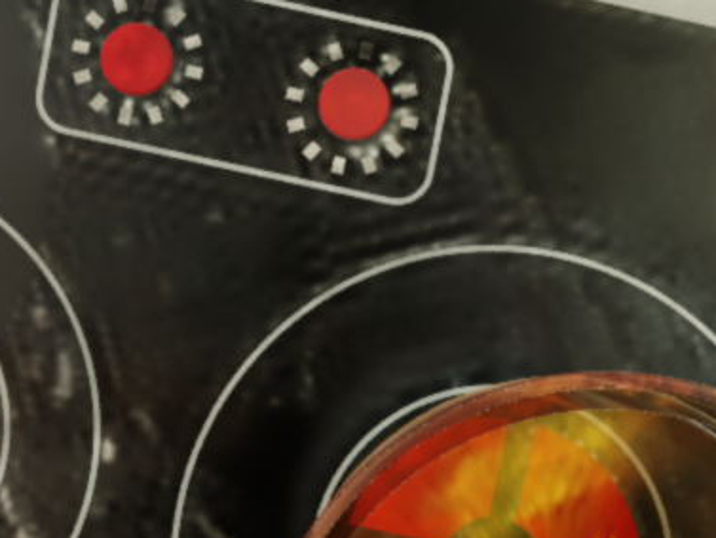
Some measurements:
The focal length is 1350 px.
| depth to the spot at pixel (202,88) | 22.4 centimetres. |
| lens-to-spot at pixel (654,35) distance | 22.6 centimetres. |
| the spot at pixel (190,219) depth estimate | 22.4 centimetres. |
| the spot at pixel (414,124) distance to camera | 22.5 centimetres. |
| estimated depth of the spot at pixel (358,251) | 22.5 centimetres. |
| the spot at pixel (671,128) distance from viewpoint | 22.6 centimetres. |
